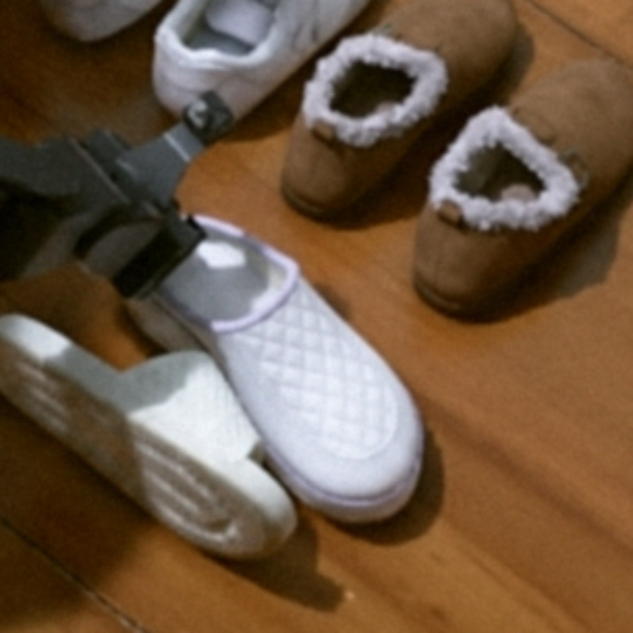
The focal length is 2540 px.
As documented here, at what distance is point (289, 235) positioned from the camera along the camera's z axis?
1.860 meters

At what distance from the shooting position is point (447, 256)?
1787mm

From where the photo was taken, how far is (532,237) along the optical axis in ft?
5.896

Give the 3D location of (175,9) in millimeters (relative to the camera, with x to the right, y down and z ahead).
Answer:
(-104, -227, 1893)

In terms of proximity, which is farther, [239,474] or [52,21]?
[52,21]

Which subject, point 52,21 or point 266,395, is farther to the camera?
point 52,21

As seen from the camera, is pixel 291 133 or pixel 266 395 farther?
pixel 291 133

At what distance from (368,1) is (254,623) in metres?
0.535

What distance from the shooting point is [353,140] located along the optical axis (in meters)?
1.803

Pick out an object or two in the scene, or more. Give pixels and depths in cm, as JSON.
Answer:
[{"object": "cream slide", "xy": [164, 449], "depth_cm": 164.9}, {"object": "tan shoe", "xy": [420, 88], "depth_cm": 183.5}]

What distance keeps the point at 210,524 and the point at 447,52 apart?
0.410 m

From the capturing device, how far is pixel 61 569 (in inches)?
67.19

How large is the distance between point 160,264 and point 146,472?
0.139 m

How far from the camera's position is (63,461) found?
175.1cm

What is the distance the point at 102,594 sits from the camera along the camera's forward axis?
169.8 cm

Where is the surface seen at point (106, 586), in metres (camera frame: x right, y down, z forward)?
(-0.141, 0.181, 1.702)

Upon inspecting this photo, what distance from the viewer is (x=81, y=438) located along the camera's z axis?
1732mm
